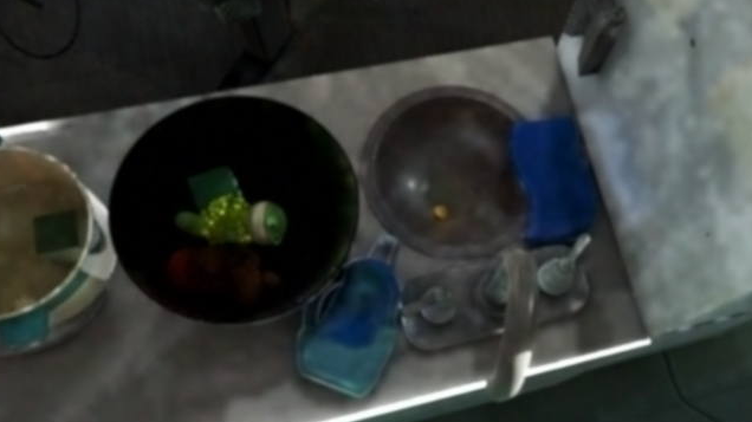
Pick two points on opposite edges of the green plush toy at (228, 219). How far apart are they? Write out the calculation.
True size: about 7.9 cm
Edge pixels: (176, 219), (285, 219)
Size in the image = 285 - 176 = 109 px
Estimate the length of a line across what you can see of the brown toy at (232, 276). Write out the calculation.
True size: about 5.4 cm
Edge pixels: (204, 246), (256, 301)
Size in the image = sqrt((256 - 204)^2 + (301 - 246)^2) = 76 px
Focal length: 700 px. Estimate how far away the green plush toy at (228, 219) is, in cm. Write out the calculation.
Distance = focal length * true size / size in the image = 700 * 7.9 / 109 = 50.7 cm
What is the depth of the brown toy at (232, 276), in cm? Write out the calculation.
Distance = focal length * true size / size in the image = 700 * 5.4 / 76 = 49.7 cm
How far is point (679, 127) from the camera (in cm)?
47.2
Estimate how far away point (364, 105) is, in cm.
62.4
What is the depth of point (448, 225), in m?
0.667
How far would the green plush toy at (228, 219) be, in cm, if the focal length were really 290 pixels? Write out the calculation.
Distance = focal length * true size / size in the image = 290 * 7.9 / 109 = 21.0 cm
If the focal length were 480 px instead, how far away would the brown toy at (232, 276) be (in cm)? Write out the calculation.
Distance = focal length * true size / size in the image = 480 * 5.4 / 76 = 34.1 cm
